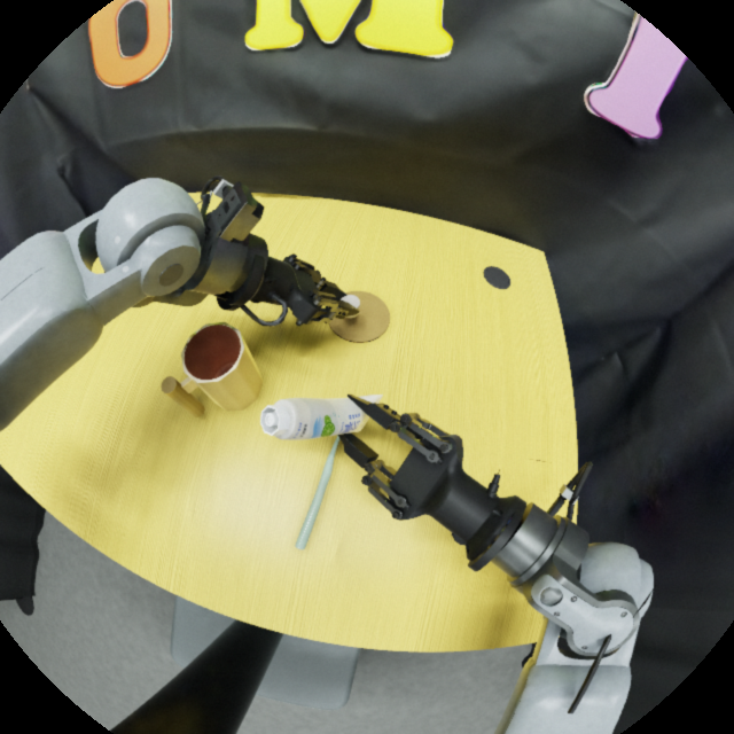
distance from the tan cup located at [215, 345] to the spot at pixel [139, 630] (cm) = 134.8
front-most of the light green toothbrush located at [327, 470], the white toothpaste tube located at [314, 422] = white toothpaste tube
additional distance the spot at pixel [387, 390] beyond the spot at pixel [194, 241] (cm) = 24.5
